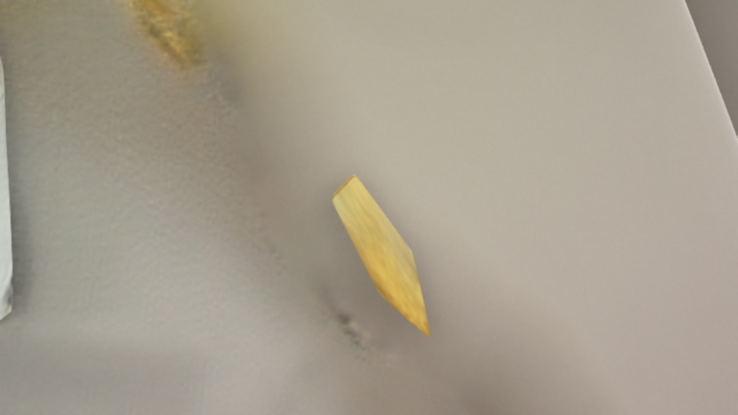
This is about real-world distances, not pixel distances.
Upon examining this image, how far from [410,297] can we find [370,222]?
0.133 ft

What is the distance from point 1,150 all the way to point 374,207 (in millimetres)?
162

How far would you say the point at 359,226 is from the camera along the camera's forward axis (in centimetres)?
30.6

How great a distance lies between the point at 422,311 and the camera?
293 mm

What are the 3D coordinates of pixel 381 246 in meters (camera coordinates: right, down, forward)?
(0.006, 0.018, 0.303)

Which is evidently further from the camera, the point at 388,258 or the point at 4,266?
the point at 388,258

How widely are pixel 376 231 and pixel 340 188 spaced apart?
0.029 metres

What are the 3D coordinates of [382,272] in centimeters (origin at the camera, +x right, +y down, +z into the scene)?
(0.6, 2.9, 29.7)

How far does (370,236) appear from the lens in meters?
0.304

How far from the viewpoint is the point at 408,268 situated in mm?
301

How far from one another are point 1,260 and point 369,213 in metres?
0.155

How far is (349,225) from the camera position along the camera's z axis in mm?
306

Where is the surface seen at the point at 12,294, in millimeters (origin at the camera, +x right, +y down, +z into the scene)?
(-142, 35, 261)

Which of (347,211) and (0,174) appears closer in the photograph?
(0,174)

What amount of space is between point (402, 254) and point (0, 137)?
0.586 feet

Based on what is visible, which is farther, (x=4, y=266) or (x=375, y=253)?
(x=375, y=253)

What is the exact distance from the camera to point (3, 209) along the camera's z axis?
265mm

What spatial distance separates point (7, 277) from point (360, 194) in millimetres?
154

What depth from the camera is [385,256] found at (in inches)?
11.83

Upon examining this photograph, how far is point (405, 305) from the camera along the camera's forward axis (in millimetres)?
292

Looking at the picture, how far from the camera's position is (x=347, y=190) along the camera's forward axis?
31.7cm
